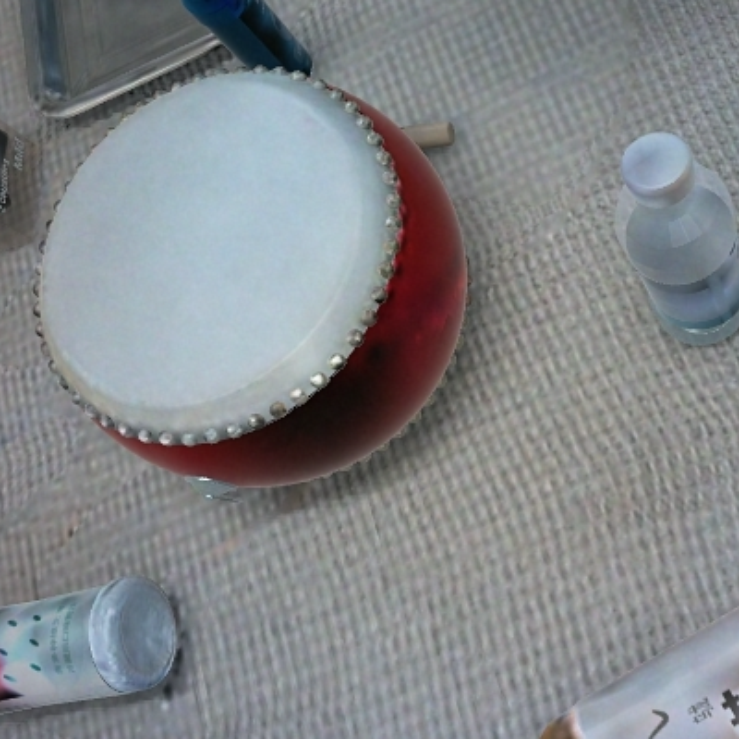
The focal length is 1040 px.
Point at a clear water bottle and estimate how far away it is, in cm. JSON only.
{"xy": [680, 292], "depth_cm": 51.2}
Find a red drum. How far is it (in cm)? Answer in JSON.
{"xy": [279, 252], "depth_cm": 53.3}
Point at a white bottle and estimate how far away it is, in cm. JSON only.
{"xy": [96, 638], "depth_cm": 57.1}
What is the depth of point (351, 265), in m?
0.520
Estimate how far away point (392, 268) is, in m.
0.525
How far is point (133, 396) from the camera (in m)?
0.530
